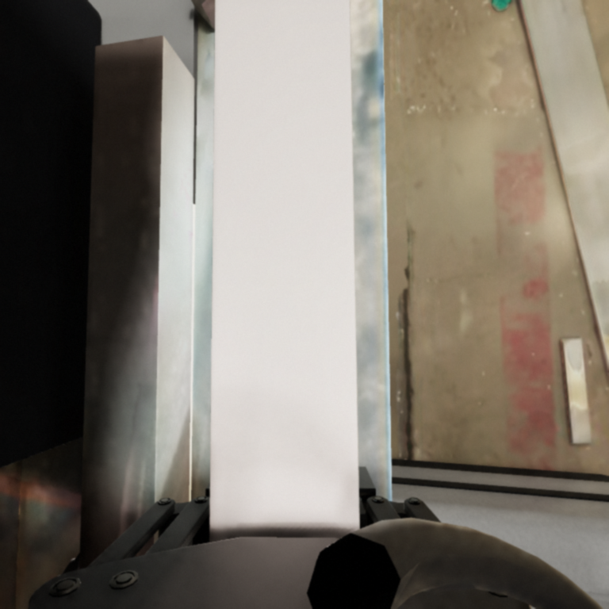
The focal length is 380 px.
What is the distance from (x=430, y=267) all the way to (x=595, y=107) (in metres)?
0.52

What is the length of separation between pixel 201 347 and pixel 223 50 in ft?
0.38

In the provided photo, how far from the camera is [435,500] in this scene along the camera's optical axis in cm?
64.8

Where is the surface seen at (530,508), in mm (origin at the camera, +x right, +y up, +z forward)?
(373, -337, 624)

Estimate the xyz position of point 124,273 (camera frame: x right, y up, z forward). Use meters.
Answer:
(-0.071, 0.012, 0.150)

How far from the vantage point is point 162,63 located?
0.15 metres

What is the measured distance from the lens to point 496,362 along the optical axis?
2.895 ft

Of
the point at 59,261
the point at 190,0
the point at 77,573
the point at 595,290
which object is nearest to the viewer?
the point at 77,573

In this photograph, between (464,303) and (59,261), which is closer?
(59,261)

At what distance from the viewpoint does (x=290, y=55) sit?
10.7 cm

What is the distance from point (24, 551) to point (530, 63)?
1.22 metres

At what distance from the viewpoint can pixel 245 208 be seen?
0.10 meters

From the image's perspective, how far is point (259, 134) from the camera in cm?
10.5

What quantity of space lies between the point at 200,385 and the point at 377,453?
0.08 m

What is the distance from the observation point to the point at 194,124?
182 mm

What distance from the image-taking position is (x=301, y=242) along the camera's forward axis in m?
0.10

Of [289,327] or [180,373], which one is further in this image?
[180,373]

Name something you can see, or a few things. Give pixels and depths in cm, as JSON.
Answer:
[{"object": "bar", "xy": [283, 472], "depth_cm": 9.8}, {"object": "silver strip", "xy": [572, 385], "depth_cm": 84.5}]
